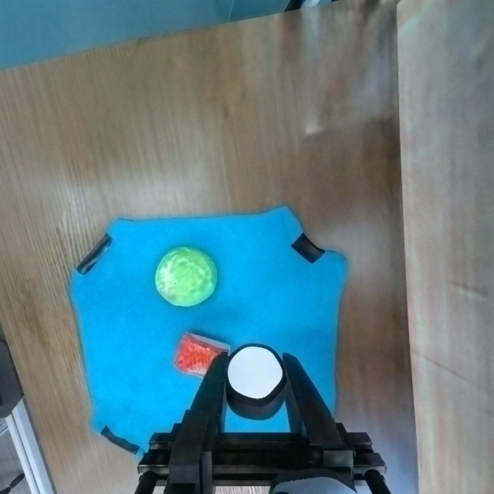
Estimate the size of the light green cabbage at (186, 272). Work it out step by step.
Actual size ≈ 5.8 cm
Opposite edges: (186, 247), (186, 306)
Apparent size = 306 - 247 = 59 px
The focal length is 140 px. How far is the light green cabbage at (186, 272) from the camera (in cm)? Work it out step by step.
Distance from the camera = focal length * actual size / apparent size = 140 * 5.8 / 59 = 13.8 cm
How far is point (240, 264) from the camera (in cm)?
15.4
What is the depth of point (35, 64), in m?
0.142
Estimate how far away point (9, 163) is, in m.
0.152
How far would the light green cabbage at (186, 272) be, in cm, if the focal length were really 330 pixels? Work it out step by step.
Distance from the camera = focal length * actual size / apparent size = 330 * 5.8 / 59 = 32.4 cm
